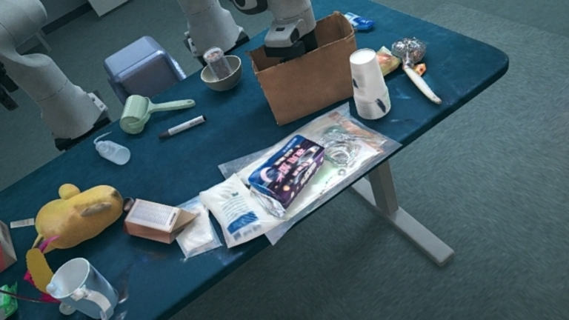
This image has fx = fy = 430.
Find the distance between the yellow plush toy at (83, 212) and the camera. 92.2 centimeters
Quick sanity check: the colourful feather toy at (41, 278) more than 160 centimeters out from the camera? Nope
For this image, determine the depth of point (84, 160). 121.5 centimeters
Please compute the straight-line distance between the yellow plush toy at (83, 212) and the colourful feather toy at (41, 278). 17.0 centimeters
